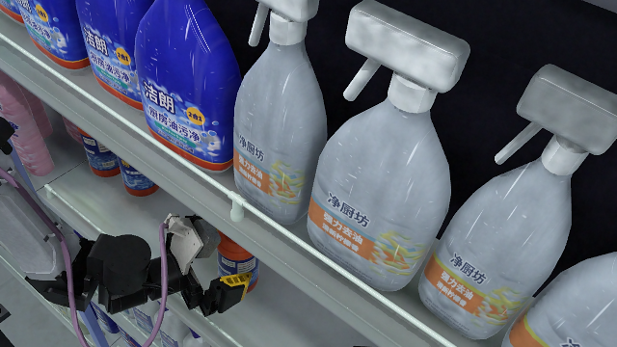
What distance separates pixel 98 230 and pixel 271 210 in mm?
488

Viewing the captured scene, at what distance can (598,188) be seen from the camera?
36.4 cm

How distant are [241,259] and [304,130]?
0.38 metres

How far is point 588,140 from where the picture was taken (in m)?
0.27

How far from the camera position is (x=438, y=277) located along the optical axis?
0.40 metres

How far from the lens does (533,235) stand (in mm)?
321

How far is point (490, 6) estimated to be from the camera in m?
0.41

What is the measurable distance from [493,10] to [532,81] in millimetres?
150

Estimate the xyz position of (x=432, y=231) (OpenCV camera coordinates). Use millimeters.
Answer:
(96, 45, 372)

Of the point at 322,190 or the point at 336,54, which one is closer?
the point at 322,190

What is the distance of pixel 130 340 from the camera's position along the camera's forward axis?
127.2cm

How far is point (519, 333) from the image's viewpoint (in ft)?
1.24

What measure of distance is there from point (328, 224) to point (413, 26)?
19.5cm

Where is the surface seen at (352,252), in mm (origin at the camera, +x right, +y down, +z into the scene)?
(39, 70, 427)

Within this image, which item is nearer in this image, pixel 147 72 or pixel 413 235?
pixel 413 235

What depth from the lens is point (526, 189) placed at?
312 millimetres

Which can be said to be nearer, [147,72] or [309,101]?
[309,101]
